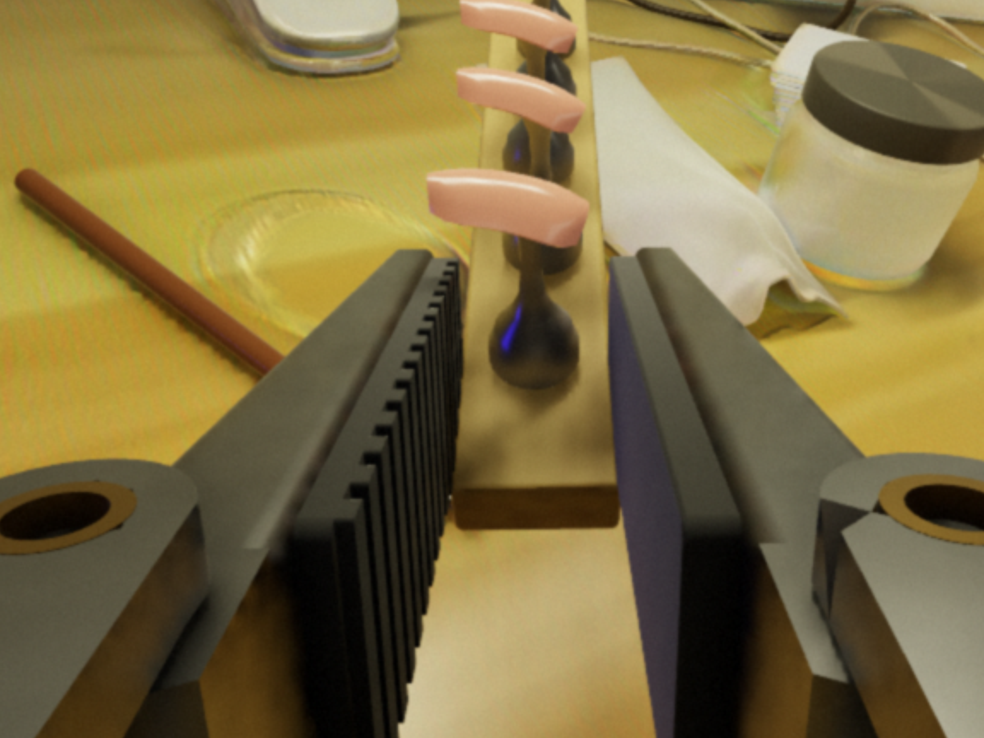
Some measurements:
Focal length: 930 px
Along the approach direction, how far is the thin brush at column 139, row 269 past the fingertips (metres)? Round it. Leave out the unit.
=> 0.10
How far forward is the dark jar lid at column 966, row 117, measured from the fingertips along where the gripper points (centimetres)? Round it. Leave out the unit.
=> 14
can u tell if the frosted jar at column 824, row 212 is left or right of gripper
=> right
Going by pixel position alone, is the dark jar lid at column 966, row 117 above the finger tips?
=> yes
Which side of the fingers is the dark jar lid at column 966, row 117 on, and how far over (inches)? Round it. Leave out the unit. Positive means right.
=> 4
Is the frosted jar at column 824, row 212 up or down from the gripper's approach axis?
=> down
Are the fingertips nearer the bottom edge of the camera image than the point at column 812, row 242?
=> yes
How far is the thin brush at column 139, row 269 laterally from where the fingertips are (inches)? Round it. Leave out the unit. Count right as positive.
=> -4
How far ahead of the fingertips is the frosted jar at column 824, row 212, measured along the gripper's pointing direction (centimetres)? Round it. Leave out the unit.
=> 15
